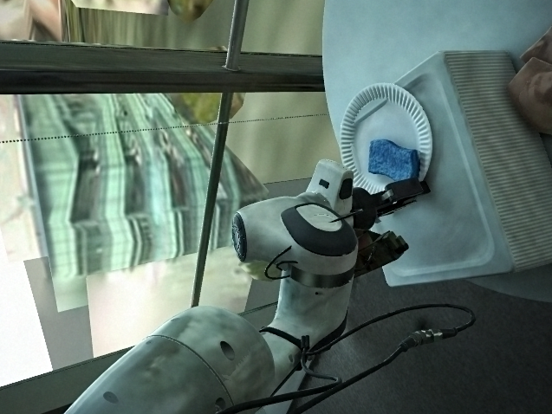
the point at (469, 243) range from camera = 0.651 m
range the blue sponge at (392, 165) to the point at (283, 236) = 0.316 m
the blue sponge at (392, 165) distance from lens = 0.740 m
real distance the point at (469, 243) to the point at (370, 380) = 1.927 m
